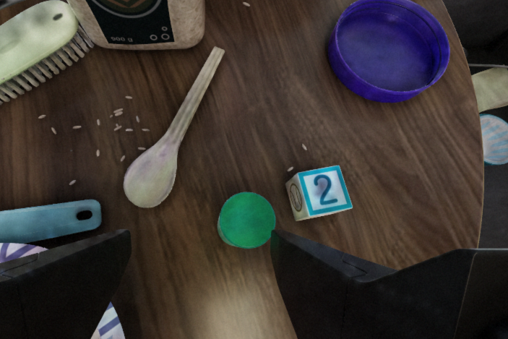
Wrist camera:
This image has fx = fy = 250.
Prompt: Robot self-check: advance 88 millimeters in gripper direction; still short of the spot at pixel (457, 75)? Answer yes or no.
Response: yes

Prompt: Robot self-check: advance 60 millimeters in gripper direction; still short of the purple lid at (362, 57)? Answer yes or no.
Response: yes

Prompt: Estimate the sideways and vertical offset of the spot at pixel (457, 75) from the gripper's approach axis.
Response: right: 214 millimeters, up: 91 millimeters

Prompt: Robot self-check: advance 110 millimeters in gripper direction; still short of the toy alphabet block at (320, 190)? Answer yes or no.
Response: no

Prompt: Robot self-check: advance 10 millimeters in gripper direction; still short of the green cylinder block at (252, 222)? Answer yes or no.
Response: yes

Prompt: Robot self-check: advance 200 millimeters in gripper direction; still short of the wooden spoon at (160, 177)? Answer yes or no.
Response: no

